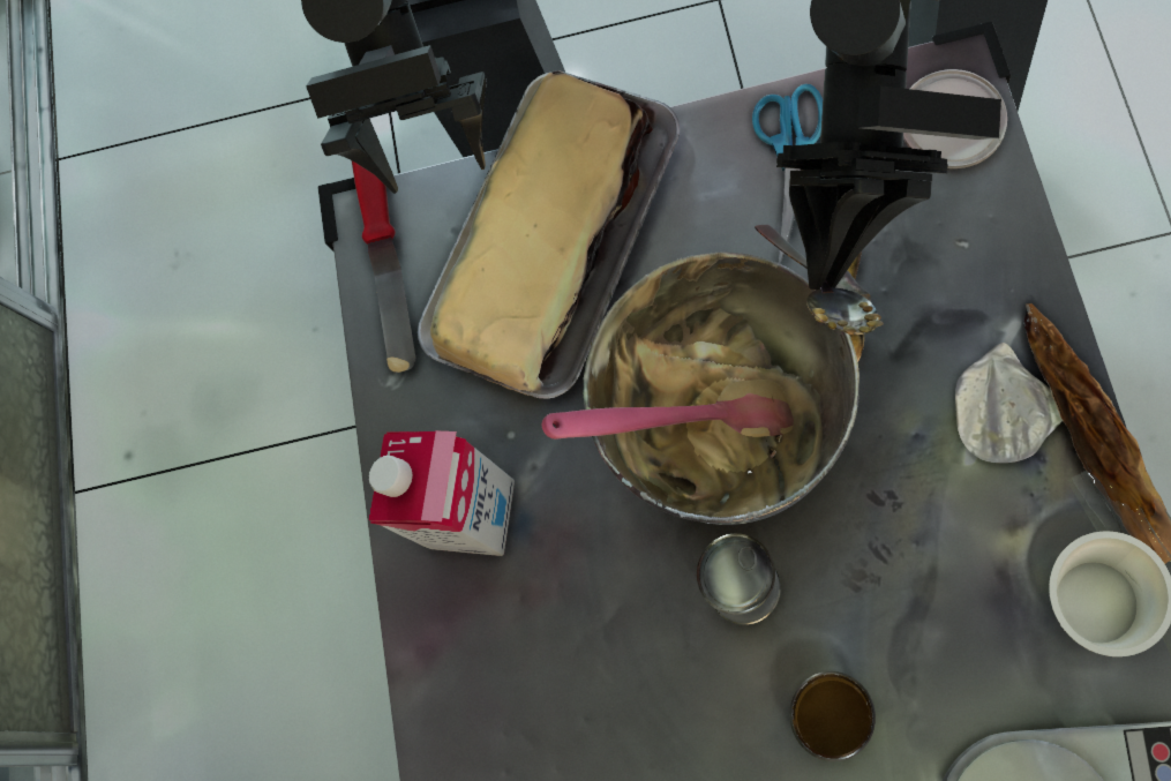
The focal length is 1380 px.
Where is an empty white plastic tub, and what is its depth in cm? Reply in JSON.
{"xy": [1100, 584], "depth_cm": 120.2}
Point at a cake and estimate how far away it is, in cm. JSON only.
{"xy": [486, 306], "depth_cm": 128.5}
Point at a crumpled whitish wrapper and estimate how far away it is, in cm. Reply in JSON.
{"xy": [1011, 418], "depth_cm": 125.9}
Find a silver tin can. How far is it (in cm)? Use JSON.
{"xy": [753, 577], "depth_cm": 114.2}
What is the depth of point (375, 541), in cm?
129.1
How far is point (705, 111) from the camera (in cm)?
140.8
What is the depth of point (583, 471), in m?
1.292
